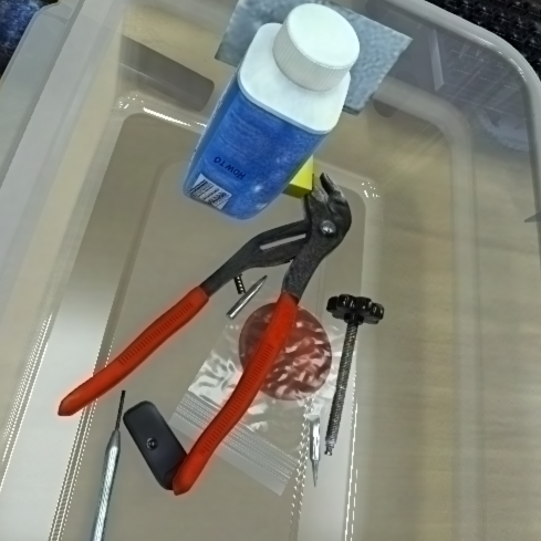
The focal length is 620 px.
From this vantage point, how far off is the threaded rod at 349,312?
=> About 39.6 centimeters.
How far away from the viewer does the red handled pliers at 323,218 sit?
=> About 42.5 centimeters.
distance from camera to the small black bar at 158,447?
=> About 33.5 centimeters.
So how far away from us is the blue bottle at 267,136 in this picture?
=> About 32.6 centimeters.
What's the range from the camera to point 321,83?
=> About 30.1 centimeters.
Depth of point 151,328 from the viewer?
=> About 34.6 centimeters.
